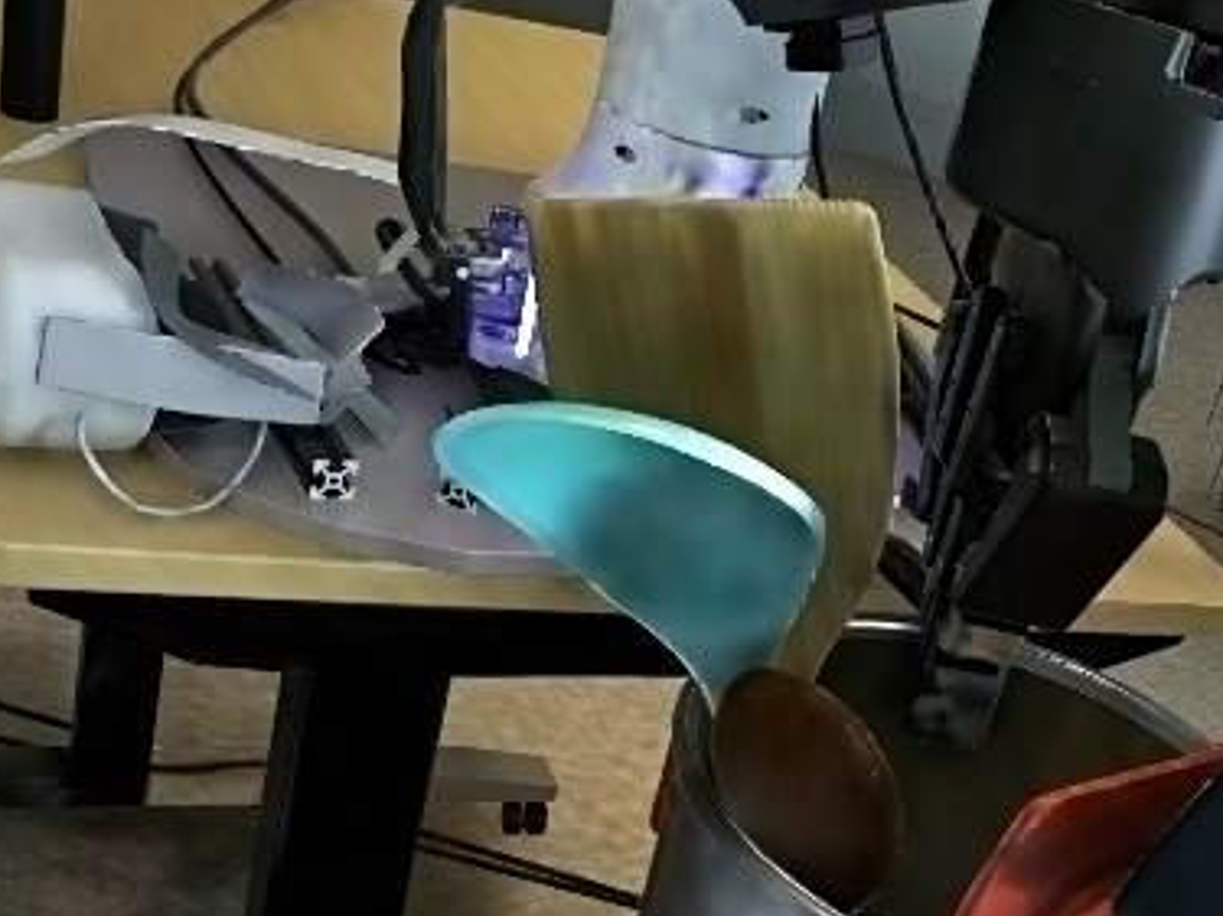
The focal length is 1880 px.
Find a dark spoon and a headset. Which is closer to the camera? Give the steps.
Dark spoon: at (820, 813), depth ≈ 33.5 cm
Headset: at (27, 350), depth ≈ 81.0 cm
Compare the depths: 33.5 < 81.0
Closer: dark spoon
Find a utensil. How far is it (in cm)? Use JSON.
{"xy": [647, 519], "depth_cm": 31.5}
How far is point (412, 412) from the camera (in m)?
0.980
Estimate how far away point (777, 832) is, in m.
0.344
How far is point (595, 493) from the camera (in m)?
0.307
